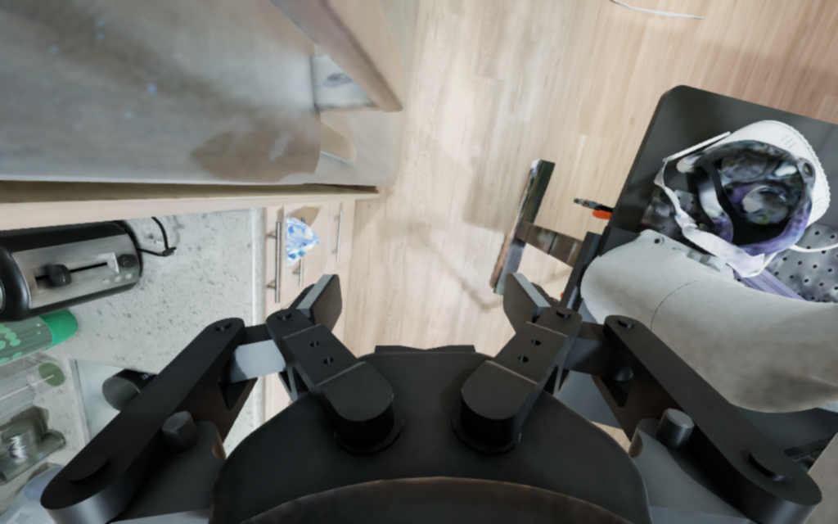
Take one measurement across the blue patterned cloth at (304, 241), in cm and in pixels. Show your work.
True size ≈ 8.3 cm
Edges: (287, 241), (319, 241)
Apparent size = 319 − 287 = 32 px
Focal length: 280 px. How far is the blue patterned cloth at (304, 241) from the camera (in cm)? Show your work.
Depth = focal length × true size / apparent size = 280 × 8.3 / 32 = 72.6 cm
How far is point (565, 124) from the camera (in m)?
1.25
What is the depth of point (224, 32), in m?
0.12
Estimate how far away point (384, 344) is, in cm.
158.5
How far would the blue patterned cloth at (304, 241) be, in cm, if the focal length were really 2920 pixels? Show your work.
Depth = focal length × true size / apparent size = 2920 × 8.3 / 32 = 757.4 cm
